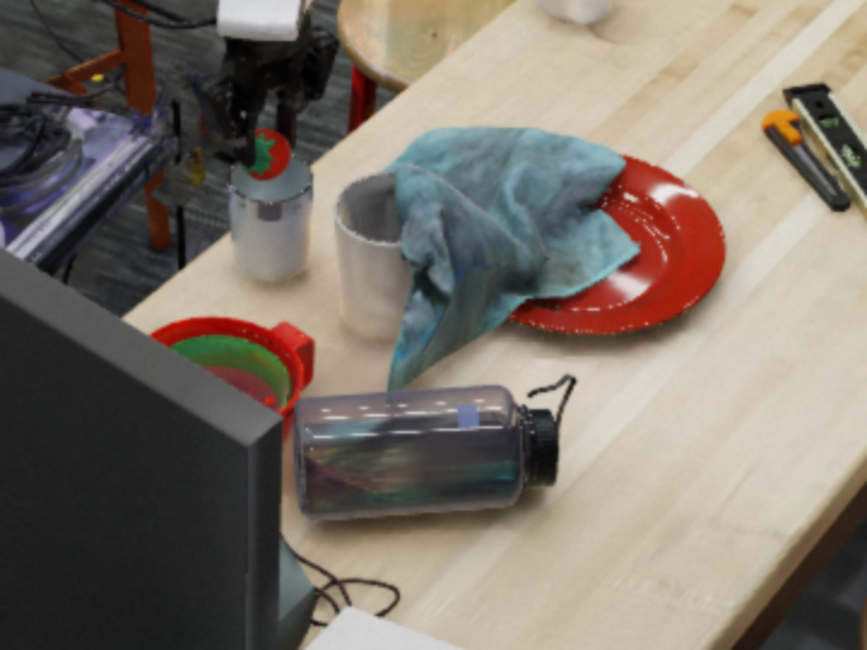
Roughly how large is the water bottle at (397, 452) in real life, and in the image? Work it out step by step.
Actual size ~ 18.8 cm
Edges: (293, 460), (534, 443)
Size in pixels = sqrt((534 - 293)**2 + (460 - 443)**2) = 242 px
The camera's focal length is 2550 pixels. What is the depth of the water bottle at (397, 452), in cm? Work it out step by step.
Distance from the camera = focal length * actual size / size in pixels = 2550 * 18.8 / 242 = 198.1 cm
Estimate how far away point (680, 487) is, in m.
2.030
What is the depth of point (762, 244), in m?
2.281
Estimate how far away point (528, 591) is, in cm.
193.6
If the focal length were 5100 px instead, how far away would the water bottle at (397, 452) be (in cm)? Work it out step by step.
Distance from the camera = focal length * actual size / size in pixels = 5100 * 18.8 / 242 = 396.2 cm
